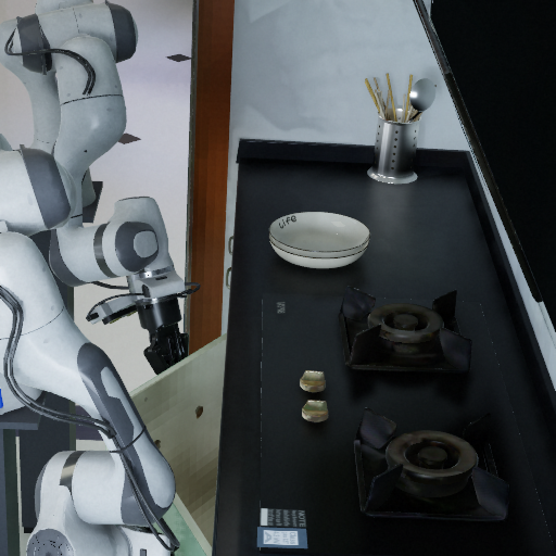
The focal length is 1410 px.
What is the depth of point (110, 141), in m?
2.414
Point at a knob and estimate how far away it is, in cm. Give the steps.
Location: (310, 381)
Endpoints: (299, 381), (325, 381)
Size in pixels = 325 - 299 = 26 px
Real size: about 4.3 cm
Distance = focal length * real size / size in pixels = 1410 * 4.3 / 26 = 233.2 cm
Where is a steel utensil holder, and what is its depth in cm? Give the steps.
Location: (397, 167)
Endpoints: (391, 183), (396, 108)
Size in pixels = sqrt((396 - 391)^2 + (183 - 108)^2) = 75 px
Real size: about 17.6 cm
Distance = focal length * real size / size in pixels = 1410 * 17.6 / 75 = 330.9 cm
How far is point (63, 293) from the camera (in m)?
3.005
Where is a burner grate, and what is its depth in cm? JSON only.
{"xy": [379, 491], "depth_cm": 200.2}
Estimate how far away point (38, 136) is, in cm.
286.9
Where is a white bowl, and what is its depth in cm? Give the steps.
Location: (304, 239)
Endpoints: (270, 234), (370, 234)
Size in pixels = 370 - 270 = 100 px
Real size: about 19.9 cm
Distance = focal length * real size / size in pixels = 1410 * 19.9 / 100 = 280.6 cm
